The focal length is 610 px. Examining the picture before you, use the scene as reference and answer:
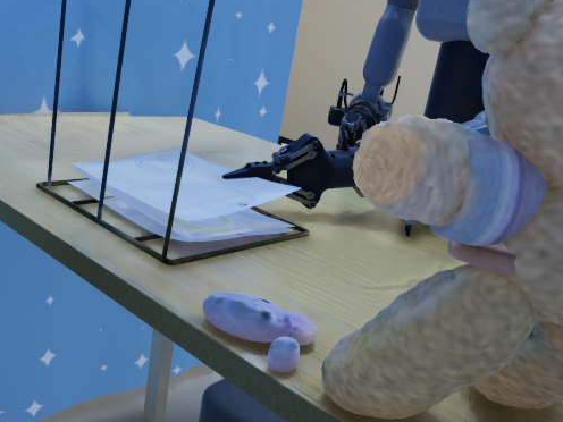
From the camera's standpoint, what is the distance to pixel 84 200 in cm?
69.3

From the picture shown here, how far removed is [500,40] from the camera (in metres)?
0.31

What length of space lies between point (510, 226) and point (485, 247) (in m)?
0.02

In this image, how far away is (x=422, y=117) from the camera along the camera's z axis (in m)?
0.33

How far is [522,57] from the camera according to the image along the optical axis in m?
0.30

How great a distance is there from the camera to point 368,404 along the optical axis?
377mm

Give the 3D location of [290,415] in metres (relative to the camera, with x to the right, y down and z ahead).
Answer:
(0.005, 0.140, 0.412)

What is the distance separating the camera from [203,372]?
1732mm

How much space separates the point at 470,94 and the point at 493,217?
31.02 inches

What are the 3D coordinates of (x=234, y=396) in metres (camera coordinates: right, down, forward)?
(-0.097, 0.376, 1.222)

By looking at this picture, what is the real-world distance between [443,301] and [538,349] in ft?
0.27

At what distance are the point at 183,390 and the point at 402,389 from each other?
1.37m

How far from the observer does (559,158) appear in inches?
11.99

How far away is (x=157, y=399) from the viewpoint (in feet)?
4.81
